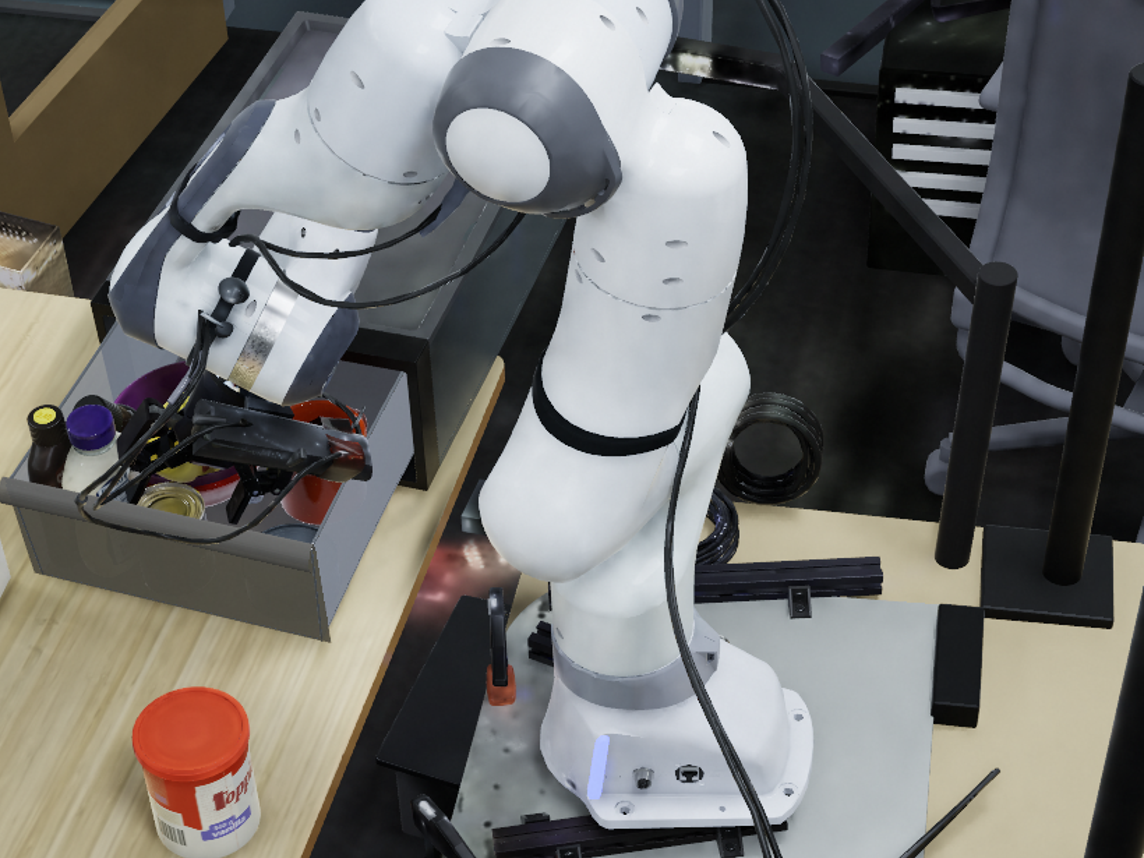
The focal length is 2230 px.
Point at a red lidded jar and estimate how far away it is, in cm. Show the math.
Pixel: (221, 822)
Opposite edges: (155, 818), (257, 795)
Apparent size = √((257 - 155)² + (818 - 795)²) = 105 px
True size ≈ 8.3 cm
Depth = focal length × true size / apparent size = 2230 × 8.3 / 105 = 176.3 cm
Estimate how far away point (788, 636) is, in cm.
196.8
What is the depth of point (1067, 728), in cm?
188.1
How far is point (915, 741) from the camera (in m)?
1.871
